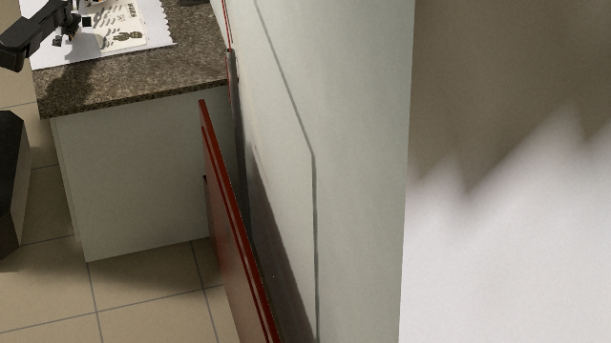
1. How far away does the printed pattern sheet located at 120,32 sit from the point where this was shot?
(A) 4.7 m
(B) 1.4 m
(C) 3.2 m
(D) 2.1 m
A
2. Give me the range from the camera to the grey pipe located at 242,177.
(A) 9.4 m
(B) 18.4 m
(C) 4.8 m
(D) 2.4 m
C
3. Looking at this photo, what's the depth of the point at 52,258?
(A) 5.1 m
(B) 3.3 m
A
